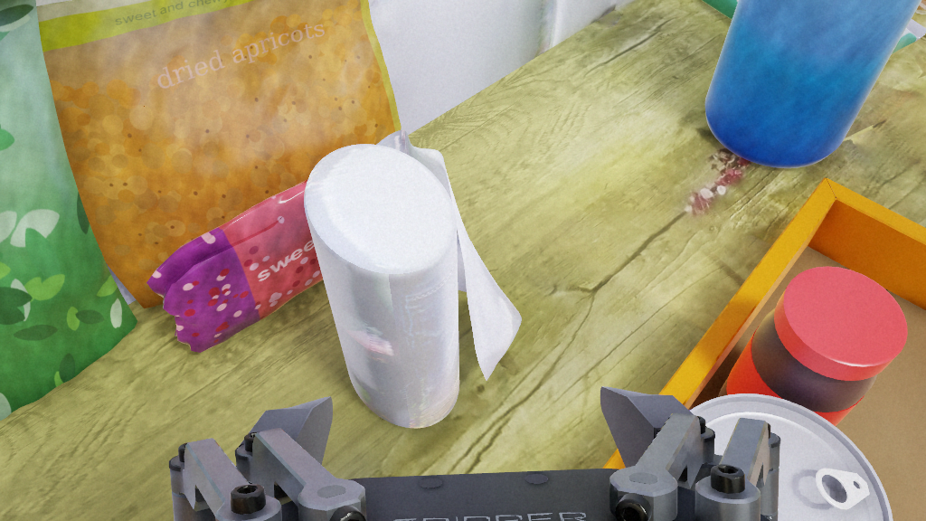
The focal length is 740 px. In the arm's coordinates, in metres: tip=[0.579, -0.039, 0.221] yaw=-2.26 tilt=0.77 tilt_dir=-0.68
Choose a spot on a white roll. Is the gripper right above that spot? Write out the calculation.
White roll: at (393, 360)
Spot straight below the gripper: below the picture
Offset right in the picture ≈ -0.031 m
Offset up in the picture ≈ 0.071 m
Picture right, in the arm's axes = (cos(yaw), sin(yaw)) = (cos(-2.26), sin(-2.26)) = (-0.636, -0.772)
Picture up, in the arm's axes = (-sin(yaw), cos(yaw)) = (0.772, -0.636)
Move = offset right · picture right + offset up · picture up = -0.031 · (-0.636, -0.772) + 0.071 · (0.772, -0.636) = (0.075, -0.021) m
Target = tip + move = (0.579, -0.039) + (0.075, -0.021) = (0.654, -0.060) m
Distance to move = √(0.075² + (-0.021)²) = 0.078 m
Lined up (within 0.02 m)? 0.078 ≥ 0.02, so no
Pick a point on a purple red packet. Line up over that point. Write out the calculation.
Purple red packet: at (250, 263)
Spot straight below the gripper: below the picture
Offset right in the picture ≈ -0.115 m
Offset up in the picture ≈ 0.146 m
Picture right, in the arm's axes = (cos(yaw), sin(yaw)) = (cos(-2.26), sin(-2.26)) = (-0.636, -0.772)
Picture up, in the arm's axes = (-sin(yaw), cos(yaw)) = (0.772, -0.636)
Move = offset right · picture right + offset up · picture up = -0.115 · (-0.636, -0.772) + 0.146 · (0.772, -0.636) = (0.186, -0.004) m
Target = tip + move = (0.579, -0.039) + (0.186, -0.004) = (0.765, -0.043) m
Distance to move = √(0.186² + (-0.004)²) = 0.186 m
Lined up before the move (within 0.02 m)? 0.186 ≥ 0.02, so no
